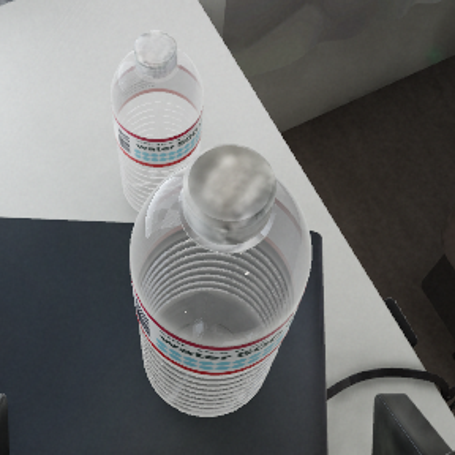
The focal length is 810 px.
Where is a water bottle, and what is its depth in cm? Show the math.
Pixel: (212, 353)
Endpoints: (131, 280), (298, 305)
Apparent size = sqrt((298 - 131)**2 + (305 - 280)**2) = 169 px
Physical size ~ 5.6 cm
Distance from the camera = focal length * physical size / apparent size = 810 * 5.6 / 169 = 26.8 cm
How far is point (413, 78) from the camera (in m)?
1.612
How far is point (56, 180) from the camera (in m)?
0.685
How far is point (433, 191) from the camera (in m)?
1.510
